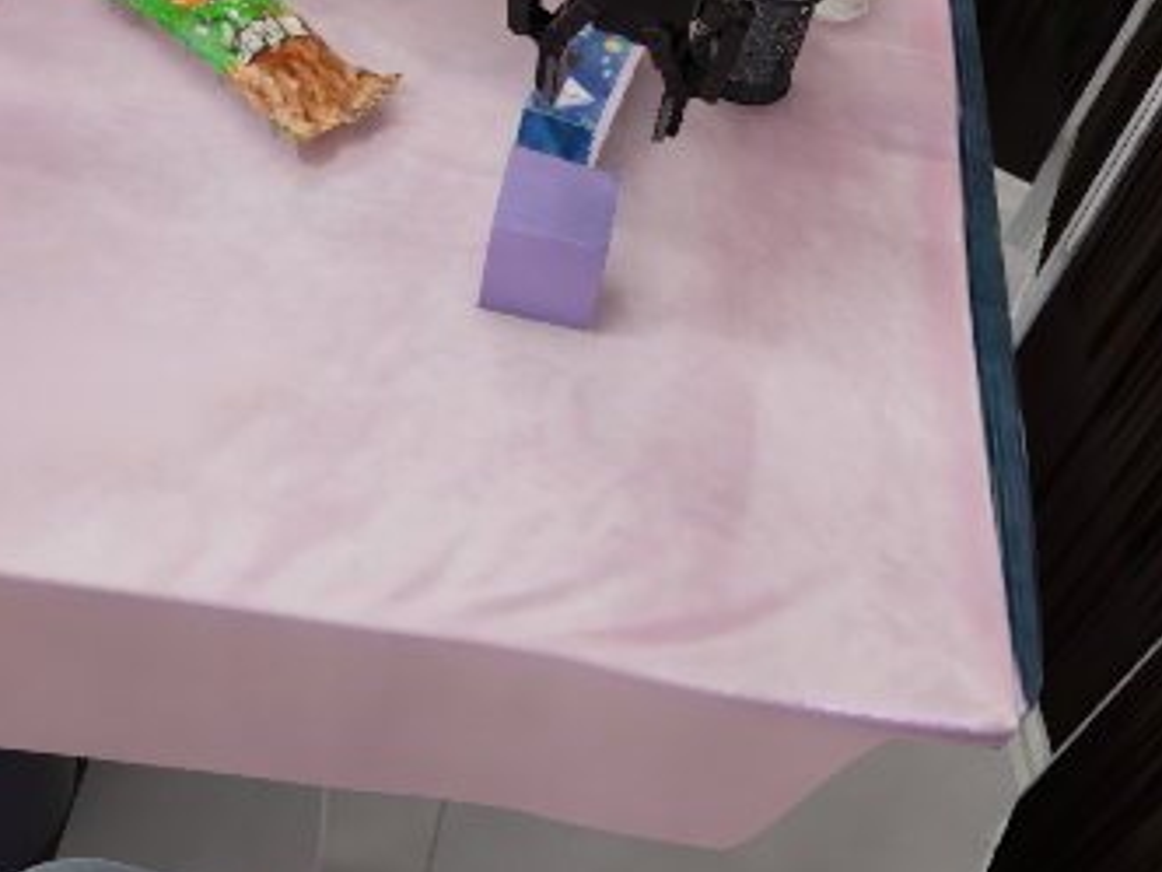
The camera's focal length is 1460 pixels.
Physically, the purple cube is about 9.8 centimeters in length.
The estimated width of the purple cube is 7.0 centimeters.
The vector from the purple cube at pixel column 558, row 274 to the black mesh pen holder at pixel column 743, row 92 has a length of 29.7 centimeters.
